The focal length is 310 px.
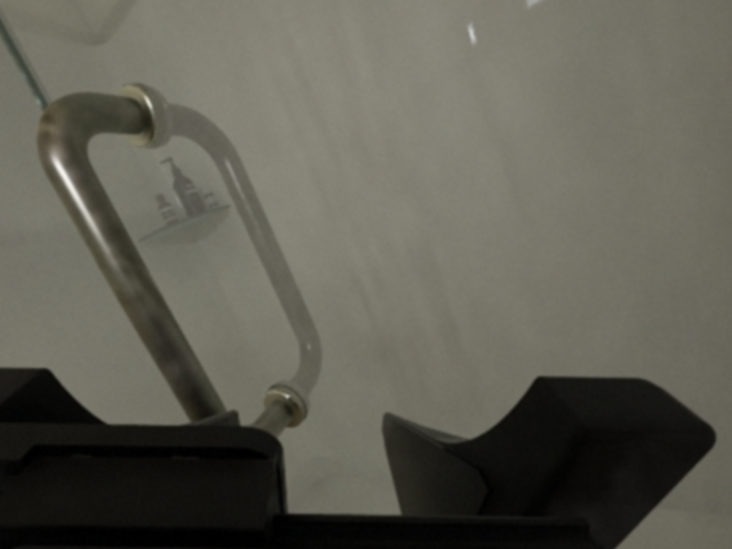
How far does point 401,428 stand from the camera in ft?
0.40

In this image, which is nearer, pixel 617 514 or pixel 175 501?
pixel 175 501

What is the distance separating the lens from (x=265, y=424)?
180mm

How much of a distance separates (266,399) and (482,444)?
0.18 metres

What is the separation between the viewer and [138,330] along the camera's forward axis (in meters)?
0.13

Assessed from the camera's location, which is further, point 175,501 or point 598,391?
point 598,391

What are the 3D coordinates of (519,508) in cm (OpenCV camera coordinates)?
(2.6, 4.3, 5.8)

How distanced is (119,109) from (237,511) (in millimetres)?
200

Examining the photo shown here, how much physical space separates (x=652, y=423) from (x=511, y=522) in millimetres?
26

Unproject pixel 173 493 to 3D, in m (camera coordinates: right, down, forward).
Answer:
(-0.022, 0.024, 0.029)

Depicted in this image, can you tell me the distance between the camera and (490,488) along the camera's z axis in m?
0.07

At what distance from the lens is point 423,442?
9.9cm

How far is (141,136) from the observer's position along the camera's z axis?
0.17m

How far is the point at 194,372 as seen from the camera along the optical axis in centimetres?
14.5

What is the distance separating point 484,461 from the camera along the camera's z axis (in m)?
0.07

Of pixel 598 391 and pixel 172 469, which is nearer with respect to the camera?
pixel 172 469

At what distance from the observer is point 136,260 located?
135 mm

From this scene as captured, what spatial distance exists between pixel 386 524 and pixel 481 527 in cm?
1.1

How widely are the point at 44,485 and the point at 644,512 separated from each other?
0.09 m

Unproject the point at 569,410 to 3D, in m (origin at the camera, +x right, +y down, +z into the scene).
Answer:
(0.028, 0.021, 0.049)

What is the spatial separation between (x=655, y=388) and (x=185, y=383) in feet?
0.55
